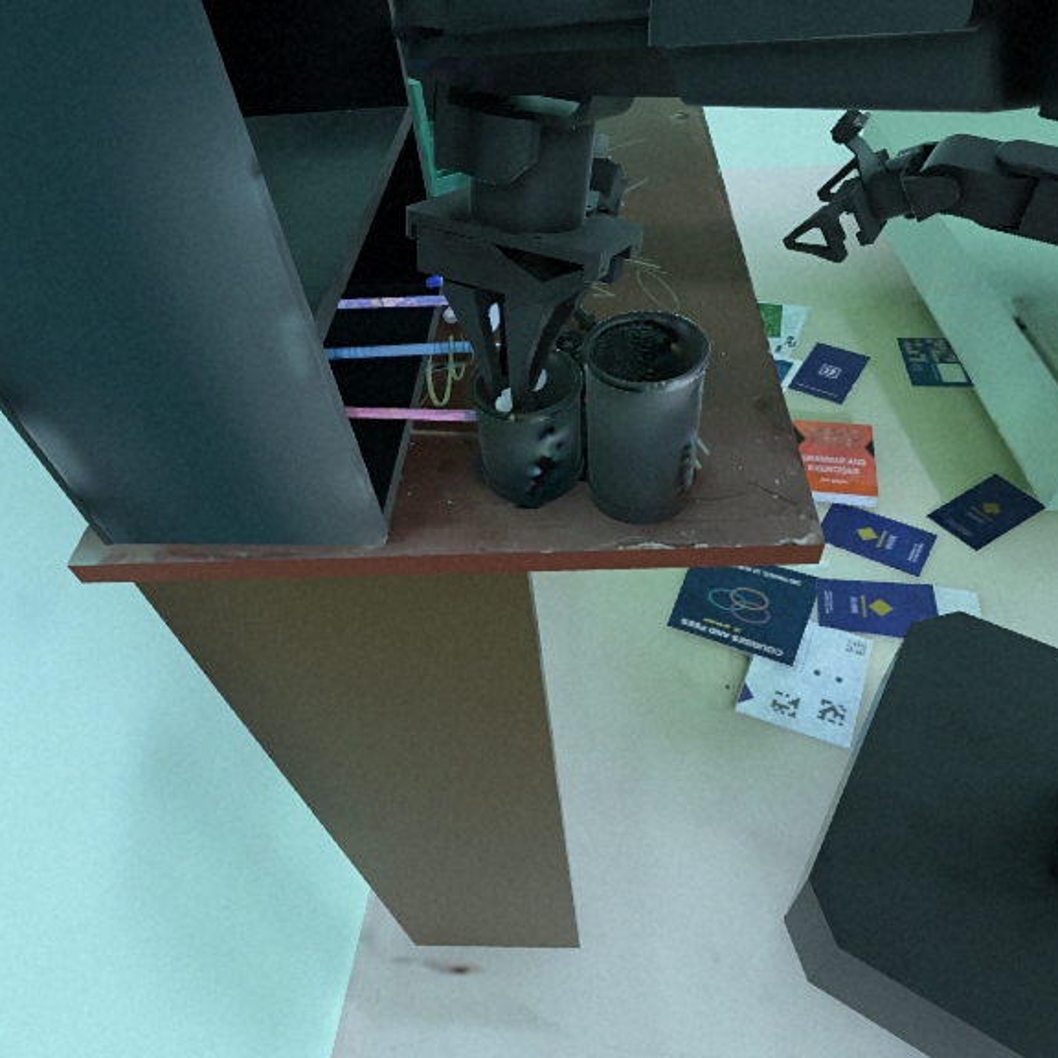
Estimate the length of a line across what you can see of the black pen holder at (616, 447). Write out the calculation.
Actual size ≈ 12.3 cm
Edges: (470, 397), (699, 424)
Size in pixels = √((699 − 470)² + (424 − 397)²) = 231 px
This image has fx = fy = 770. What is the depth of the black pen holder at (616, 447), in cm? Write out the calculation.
Distance = focal length × actual size ÷ size in pixels = 770 × 12.3 ÷ 231 = 41.0 cm
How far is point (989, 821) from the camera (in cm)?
107.6
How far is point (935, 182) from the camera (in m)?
0.819
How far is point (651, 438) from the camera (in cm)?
39.2
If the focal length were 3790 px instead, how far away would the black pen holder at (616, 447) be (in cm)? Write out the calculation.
Distance = focal length × actual size ÷ size in pixels = 3790 × 12.3 ÷ 231 = 201.8 cm
